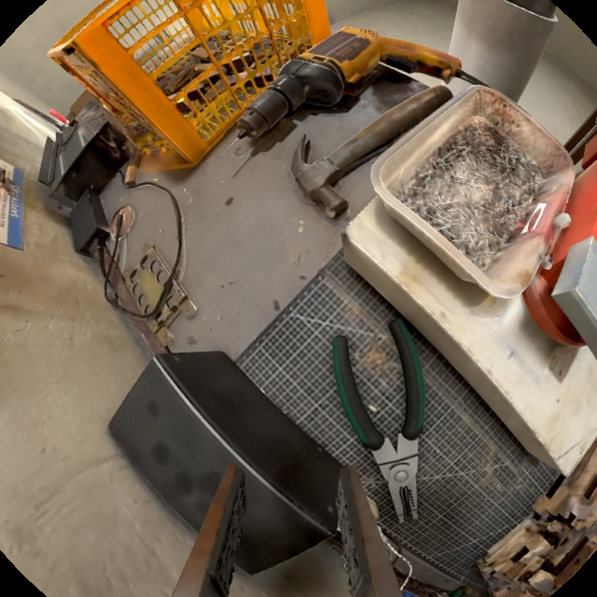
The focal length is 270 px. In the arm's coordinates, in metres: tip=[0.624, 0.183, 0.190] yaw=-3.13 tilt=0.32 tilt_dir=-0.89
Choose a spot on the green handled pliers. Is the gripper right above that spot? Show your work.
Green handled pliers: at (401, 469)
Going straight down, the gripper lands at: (327, 404)
Error right in the image ~ 0.072 m
Error up in the image ~ -0.064 m
Image right, in the arm's axes = (cos(yaw), sin(yaw)) = (cos(-3.13), sin(-3.13)) = (-1.000, -0.012)
Image up, in the arm's axes = (-sin(yaw), cos(yaw)) = (0.012, -1.000)
Move = error right * image right + error up * image up = 0.072 * (-1.000, -0.012) + (-0.064) * (0.012, -1.000) = (-0.073, 0.063) m
Target = tip + move = (0.624, 0.183) + (-0.073, 0.063) = (0.551, 0.246) m
Distance to move = sqrt((-0.073)**2 + 0.063**2) = 0.096 m
Lined up (within 0.02 m)? 0.096 >= 0.02, so no
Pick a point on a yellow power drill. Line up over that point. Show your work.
Yellow power drill: at (304, 76)
Going straight down, the gripper lands at: (327, 404)
Error right in the image ~ -0.008 m
Error up in the image ~ 0.348 m
Image right, in the arm's axes = (cos(yaw), sin(yaw)) = (cos(-3.13), sin(-3.13)) = (-1.000, -0.012)
Image up, in the arm's axes = (-sin(yaw), cos(yaw)) = (0.012, -1.000)
Move = error right * image right + error up * image up = -0.008 * (-1.000, -0.012) + 0.348 * (0.012, -1.000) = (0.012, -0.348) m
Target = tip + move = (0.624, 0.183) + (0.012, -0.348) = (0.636, -0.165) m
Distance to move = sqrt(0.012**2 + (-0.348)**2) = 0.348 m
Lined up before moving (within 0.02 m)? 0.348 >= 0.02, so no
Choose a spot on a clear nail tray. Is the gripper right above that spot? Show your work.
Clear nail tray: at (428, 204)
Going straight down, the gripper lands at: (327, 404)
Error right in the image ~ 0.081 m
Error up in the image ~ 0.151 m
Image right, in the arm's axes = (cos(yaw), sin(yaw)) = (cos(-3.13), sin(-3.13)) = (-1.000, -0.012)
Image up, in the arm's axes = (-sin(yaw), cos(yaw)) = (0.012, -1.000)
Move = error right * image right + error up * image up = 0.081 * (-1.000, -0.012) + 0.151 * (0.012, -1.000) = (-0.079, -0.152) m
Target = tip + move = (0.624, 0.183) + (-0.079, -0.152) = (0.545, 0.031) m
Distance to move = sqrt((-0.079)**2 + (-0.152)**2) = 0.171 m
Lined up (within 0.02 m)? 0.171 >= 0.02, so no
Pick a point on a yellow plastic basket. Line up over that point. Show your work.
Yellow plastic basket: at (108, 69)
Going straight down, the gripper lands at: (327, 404)
Error right in the image ~ -0.166 m
Error up in the image ~ 0.291 m
Image right, in the arm's axes = (cos(yaw), sin(yaw)) = (cos(-3.13), sin(-3.13)) = (-1.000, -0.012)
Image up, in the arm's axes = (-sin(yaw), cos(yaw)) = (0.012, -1.000)
Move = error right * image right + error up * image up = -0.166 * (-1.000, -0.012) + 0.291 * (0.012, -1.000) = (0.169, -0.289) m
Target = tip + move = (0.624, 0.183) + (0.169, -0.289) = (0.793, -0.106) m
Distance to move = sqrt(0.169**2 + (-0.289)**2) = 0.335 m
Lined up before moving (within 0.02 m)? 0.335 >= 0.02, so no
